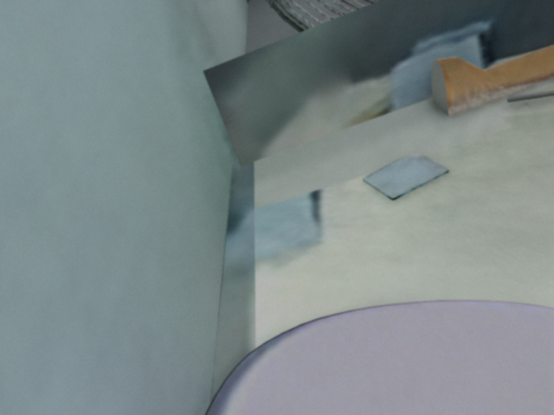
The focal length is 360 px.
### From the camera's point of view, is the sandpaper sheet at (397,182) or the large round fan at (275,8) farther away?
large round fan

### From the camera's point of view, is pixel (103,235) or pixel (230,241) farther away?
pixel (230,241)

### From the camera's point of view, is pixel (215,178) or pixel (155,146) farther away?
pixel (215,178)

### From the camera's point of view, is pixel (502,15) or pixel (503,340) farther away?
pixel (502,15)

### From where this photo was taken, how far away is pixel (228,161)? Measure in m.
0.54

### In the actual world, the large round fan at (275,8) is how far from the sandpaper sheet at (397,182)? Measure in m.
0.50

